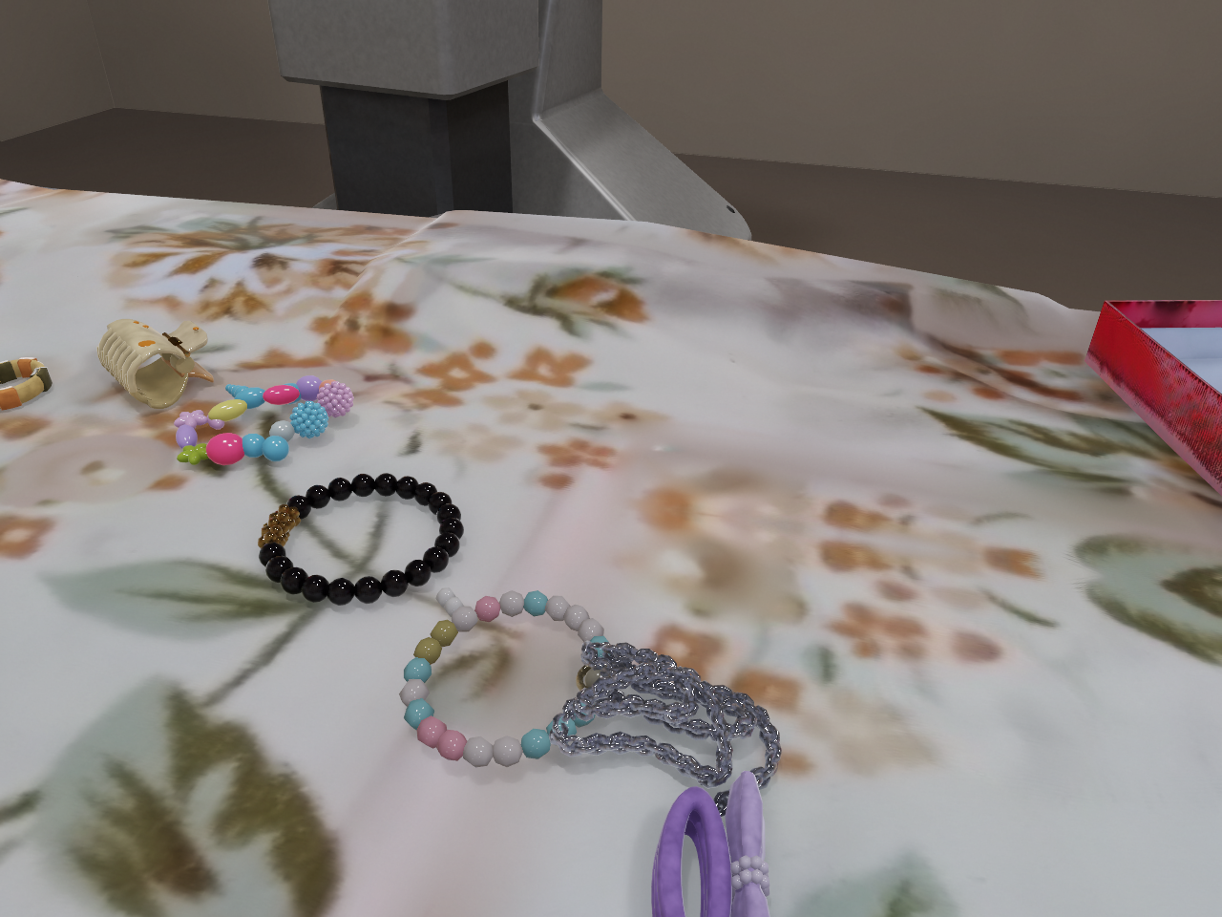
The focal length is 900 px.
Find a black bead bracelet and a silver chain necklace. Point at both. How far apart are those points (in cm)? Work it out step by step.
Black bead bracelet: pixel (272, 560), depth ≈ 26.6 cm
Silver chain necklace: pixel (657, 710), depth ≈ 21.9 cm
Difference in the image plane ≈ 11.6 cm
Depth difference = 26.6 - 21.9 = 4.7 cm
Total distance = √(difference in the image plane² + depth difference²) = √(11.6² + 4.7²) = 12.5 cm
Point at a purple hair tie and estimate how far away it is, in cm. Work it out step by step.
Position in the image: (743, 884)
Opposite edges: (658, 843), (764, 843)
Span in pixels = 764 - 658 = 106 px
Actual span ≈ 2.2 cm
Distance from the camera = focal length · actual span / span in pixels = 900 · 2.2 / 106 = 18.7 cm
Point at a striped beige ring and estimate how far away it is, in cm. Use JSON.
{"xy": [11, 394], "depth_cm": 35.0}
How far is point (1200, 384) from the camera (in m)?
0.33
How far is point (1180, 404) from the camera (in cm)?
34.1
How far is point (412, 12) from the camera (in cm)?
65.7
